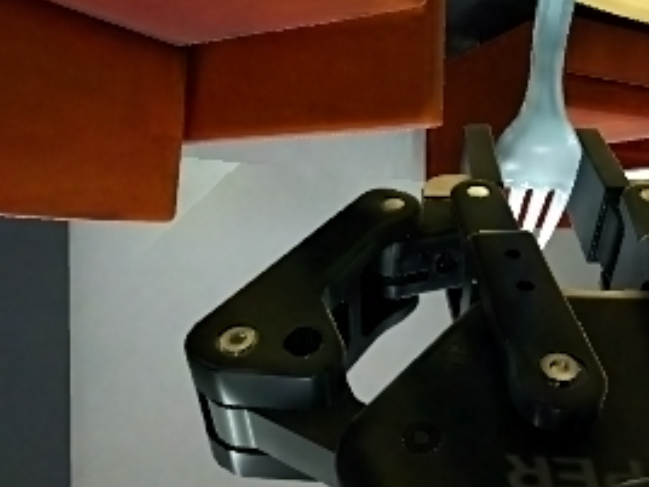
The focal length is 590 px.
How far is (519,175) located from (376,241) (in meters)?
0.062

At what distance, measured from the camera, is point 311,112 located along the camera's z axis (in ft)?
3.837

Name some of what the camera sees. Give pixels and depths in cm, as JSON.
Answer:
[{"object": "utensil", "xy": [541, 122], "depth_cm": 14.5}]

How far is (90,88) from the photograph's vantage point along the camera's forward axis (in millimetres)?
1169

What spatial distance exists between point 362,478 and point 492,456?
0.66 inches

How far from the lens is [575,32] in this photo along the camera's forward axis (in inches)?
67.40

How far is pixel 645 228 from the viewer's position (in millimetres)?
107

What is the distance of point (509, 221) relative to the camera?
0.112 m

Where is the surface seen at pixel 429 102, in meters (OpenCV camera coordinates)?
(0.194, -0.246, 1.031)

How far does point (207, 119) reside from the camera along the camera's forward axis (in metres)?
1.326

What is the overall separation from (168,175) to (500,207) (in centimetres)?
129.1

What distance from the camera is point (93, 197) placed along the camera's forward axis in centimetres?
121.2

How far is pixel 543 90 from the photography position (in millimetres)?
145

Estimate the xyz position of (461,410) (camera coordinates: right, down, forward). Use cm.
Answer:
(1.9, 2.3, 7.8)

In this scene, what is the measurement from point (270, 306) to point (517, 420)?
4.2 centimetres
